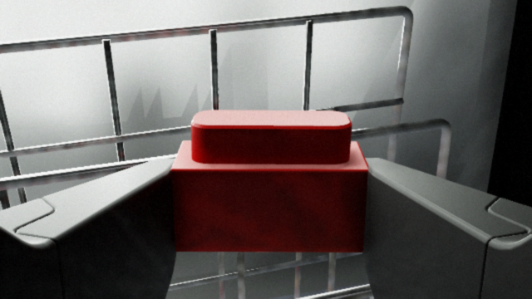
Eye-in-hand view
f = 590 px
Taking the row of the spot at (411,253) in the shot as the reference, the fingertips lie above it.
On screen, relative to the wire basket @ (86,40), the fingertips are lower.
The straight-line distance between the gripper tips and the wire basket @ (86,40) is 72 mm.
